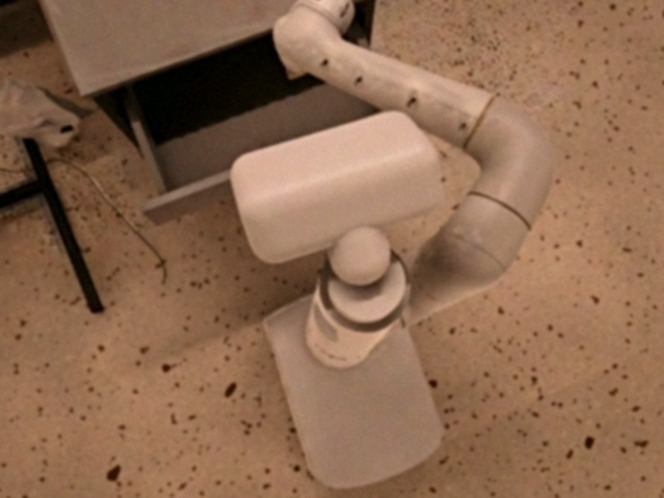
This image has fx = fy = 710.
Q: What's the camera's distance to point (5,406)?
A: 2.02 meters
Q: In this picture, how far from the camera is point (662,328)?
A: 2.05 meters
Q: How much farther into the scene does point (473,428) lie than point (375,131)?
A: 1.20 meters
